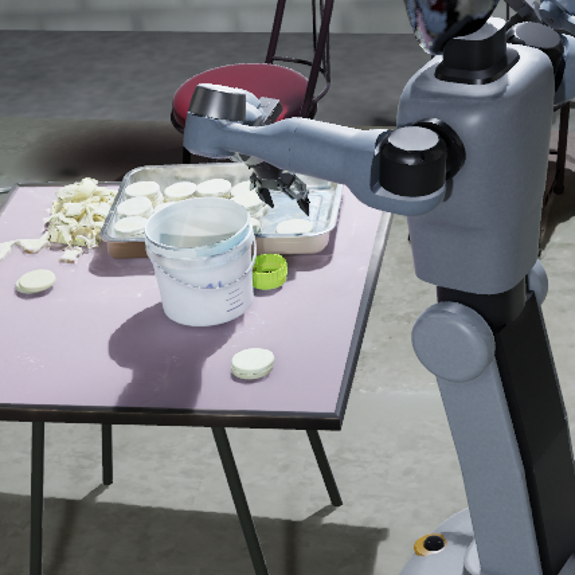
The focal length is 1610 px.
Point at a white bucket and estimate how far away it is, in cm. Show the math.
Pixel: (211, 290)
Edge pixels: (190, 199), (218, 323)
Size in the image = √((218 - 190)² + (323 - 199)²) = 127 px
Physical size ≈ 25.5 cm
Distance = focal length × physical size / size in the image = 1610 × 25.5 / 127 = 323.3 cm
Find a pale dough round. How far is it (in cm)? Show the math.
Pixel: (31, 285)
Edge pixels: (18, 280), (56, 280)
Size in the image = 56 - 18 = 38 px
Physical size ≈ 7.8 cm
Distance = focal length × physical size / size in the image = 1610 × 7.8 / 38 = 330.5 cm
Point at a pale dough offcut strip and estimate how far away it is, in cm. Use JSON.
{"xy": [45, 242], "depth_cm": 337.1}
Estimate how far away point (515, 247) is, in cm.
263.1
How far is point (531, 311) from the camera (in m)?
2.792
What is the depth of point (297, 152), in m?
2.516
